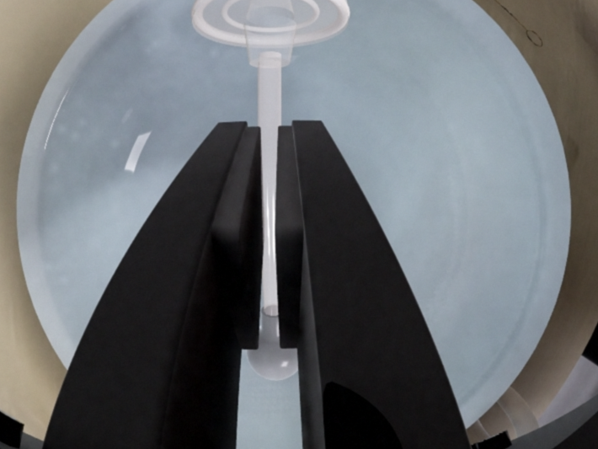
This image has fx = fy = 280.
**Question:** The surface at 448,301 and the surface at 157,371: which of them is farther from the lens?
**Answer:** The surface at 448,301.

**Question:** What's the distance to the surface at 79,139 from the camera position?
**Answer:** 8.1 centimetres.

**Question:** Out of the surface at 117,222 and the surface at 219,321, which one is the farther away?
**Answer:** The surface at 117,222.

